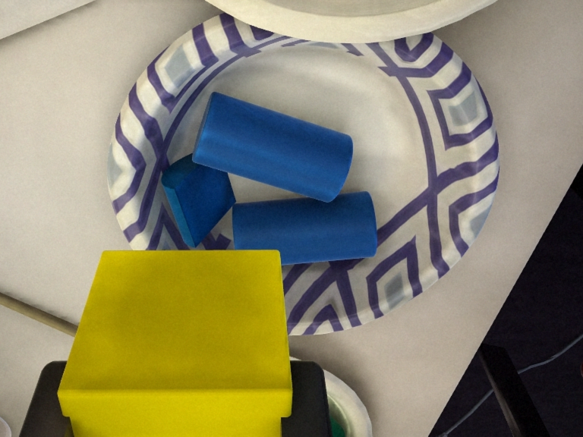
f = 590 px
What's the biggest dimension of the blue cylinder seen at 288,146?
6.1cm

Can I get the width of the blue cylinder seen at 288,146?
2.8cm

Let me know the depth of the blue cylinder seen at 288,146.
22.9cm

